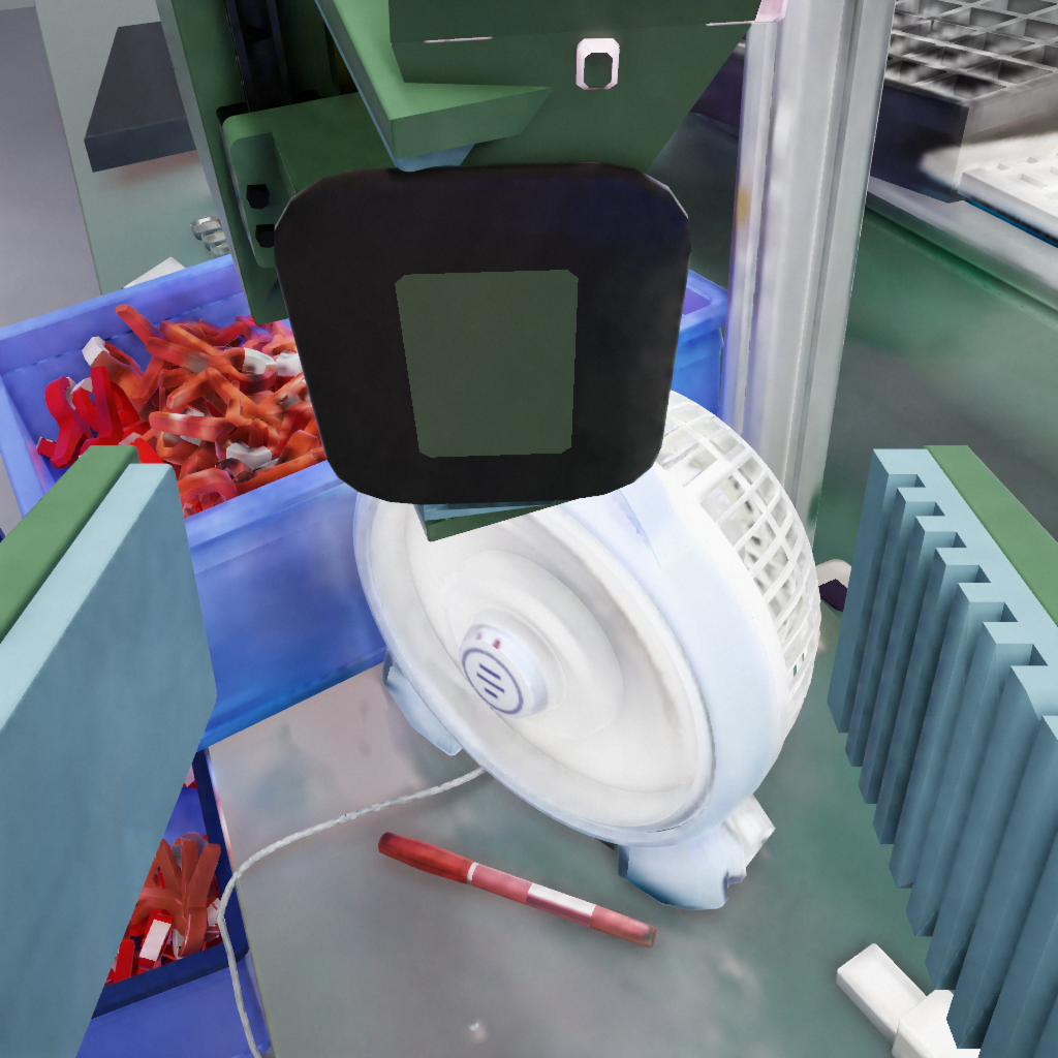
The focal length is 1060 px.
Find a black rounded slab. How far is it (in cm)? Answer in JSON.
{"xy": [480, 391], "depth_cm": 10.5}
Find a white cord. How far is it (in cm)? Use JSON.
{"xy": [455, 783], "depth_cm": 56.6}
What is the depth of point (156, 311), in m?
0.76
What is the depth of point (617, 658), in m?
0.44
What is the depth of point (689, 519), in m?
0.39
